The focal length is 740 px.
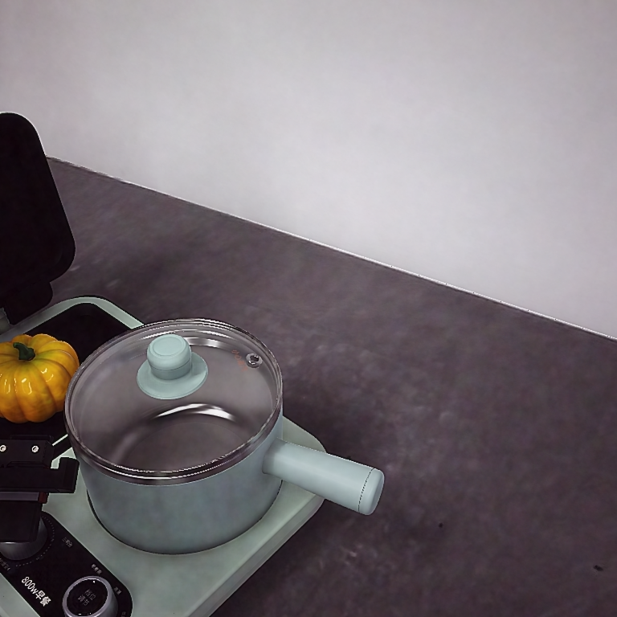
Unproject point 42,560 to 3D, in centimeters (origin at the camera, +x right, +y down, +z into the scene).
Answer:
(-19.1, 18.1, 53.4)

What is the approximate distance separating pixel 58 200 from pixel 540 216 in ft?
1.602

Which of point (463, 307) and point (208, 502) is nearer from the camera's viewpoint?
point (208, 502)

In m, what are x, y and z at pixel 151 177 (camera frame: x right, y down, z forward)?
(-0.221, -0.184, 1.043)

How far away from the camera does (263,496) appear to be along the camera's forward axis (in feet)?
1.809

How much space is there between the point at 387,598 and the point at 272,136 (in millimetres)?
546

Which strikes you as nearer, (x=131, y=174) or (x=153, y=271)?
(x=153, y=271)

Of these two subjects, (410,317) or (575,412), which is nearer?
(575,412)

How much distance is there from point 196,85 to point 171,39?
59mm

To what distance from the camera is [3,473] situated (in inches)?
16.06

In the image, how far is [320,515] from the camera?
0.629 metres

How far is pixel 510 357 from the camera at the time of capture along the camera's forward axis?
0.779 metres

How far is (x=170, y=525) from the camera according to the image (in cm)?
51.6

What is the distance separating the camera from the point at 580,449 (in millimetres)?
683

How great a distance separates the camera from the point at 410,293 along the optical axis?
86.5 cm

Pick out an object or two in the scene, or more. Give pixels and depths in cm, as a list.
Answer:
- small green pot [193, 524]: 51.9 cm
- clear lid [135, 426]: 50.1 cm

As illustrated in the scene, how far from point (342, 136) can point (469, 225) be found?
0.572ft

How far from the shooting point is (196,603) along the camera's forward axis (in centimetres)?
50.8
